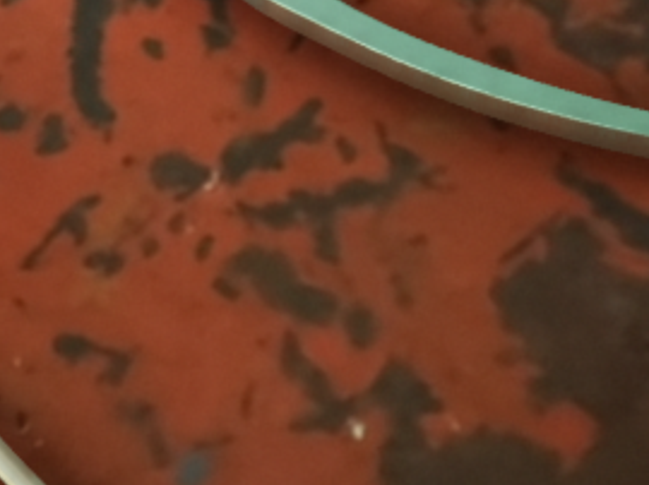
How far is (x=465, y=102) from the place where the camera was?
8.44 inches

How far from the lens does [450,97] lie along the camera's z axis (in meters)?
0.215

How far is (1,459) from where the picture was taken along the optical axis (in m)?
0.205

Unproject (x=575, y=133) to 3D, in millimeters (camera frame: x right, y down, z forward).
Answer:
(37, -16, 208)

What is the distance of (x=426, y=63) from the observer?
0.693 feet

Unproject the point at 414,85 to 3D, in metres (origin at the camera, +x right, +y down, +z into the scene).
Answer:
(0.014, -0.024, 0.218)

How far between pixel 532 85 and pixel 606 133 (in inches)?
0.51

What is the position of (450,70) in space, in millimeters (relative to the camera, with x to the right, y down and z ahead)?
(19, -25, 210)

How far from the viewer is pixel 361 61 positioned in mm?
221

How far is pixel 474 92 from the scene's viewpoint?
8.23 inches

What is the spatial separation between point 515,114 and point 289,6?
1.53 inches

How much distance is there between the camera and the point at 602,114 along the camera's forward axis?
203 millimetres

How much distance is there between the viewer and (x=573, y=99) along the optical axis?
0.205 m

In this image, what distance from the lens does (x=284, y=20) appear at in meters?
0.224
